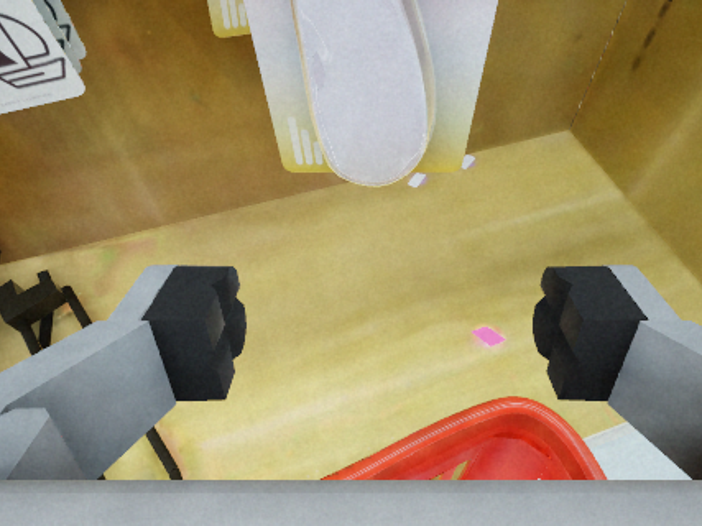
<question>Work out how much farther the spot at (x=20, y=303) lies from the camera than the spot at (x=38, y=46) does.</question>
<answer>15.9 centimetres.</answer>
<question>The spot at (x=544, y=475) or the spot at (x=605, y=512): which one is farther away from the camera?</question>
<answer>The spot at (x=544, y=475).</answer>
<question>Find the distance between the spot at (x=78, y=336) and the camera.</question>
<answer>6.8 centimetres.</answer>
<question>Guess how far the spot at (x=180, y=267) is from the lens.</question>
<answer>8.3 centimetres.</answer>
